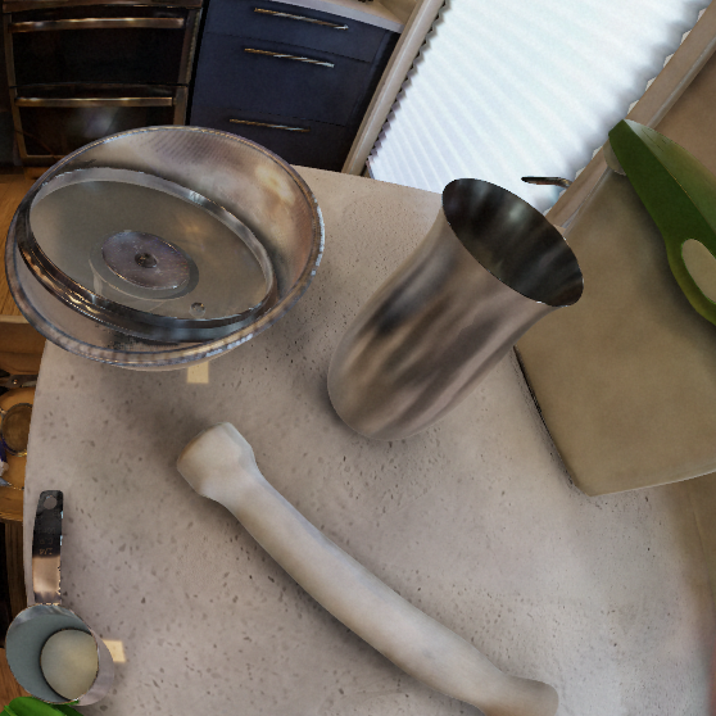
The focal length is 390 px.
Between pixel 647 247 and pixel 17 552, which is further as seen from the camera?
pixel 17 552

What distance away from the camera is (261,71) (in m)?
1.136

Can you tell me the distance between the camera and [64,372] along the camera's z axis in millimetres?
207

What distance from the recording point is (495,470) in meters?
0.283

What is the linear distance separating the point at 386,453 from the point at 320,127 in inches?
60.65

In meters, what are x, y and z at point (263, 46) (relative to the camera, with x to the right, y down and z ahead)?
(-0.348, -1.075, 1.049)

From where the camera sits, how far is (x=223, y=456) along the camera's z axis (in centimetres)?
18.5

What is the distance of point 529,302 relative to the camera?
13.7 centimetres

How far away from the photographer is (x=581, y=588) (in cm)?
25.1

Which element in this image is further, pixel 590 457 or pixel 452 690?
pixel 590 457

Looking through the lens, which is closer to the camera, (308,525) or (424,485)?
(308,525)

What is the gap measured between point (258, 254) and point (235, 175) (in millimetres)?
69

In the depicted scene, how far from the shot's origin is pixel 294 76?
118.5 centimetres

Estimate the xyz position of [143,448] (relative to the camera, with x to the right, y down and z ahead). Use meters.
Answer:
(-0.127, 0.056, 0.208)

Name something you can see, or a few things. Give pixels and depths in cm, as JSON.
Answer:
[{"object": "wooden pestle", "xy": [528, 707], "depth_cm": 15.6}, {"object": "oven door", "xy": [154, 41], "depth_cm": 87.2}, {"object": "tall metal container", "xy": [519, 264], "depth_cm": 19.4}, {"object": "glass saucepan lid", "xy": [154, 272], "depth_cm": 21.5}, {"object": "drawer", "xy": [330, 37], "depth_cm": 106.6}]

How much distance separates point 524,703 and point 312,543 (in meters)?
0.168

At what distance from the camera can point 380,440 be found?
0.265m

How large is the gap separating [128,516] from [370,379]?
0.160m
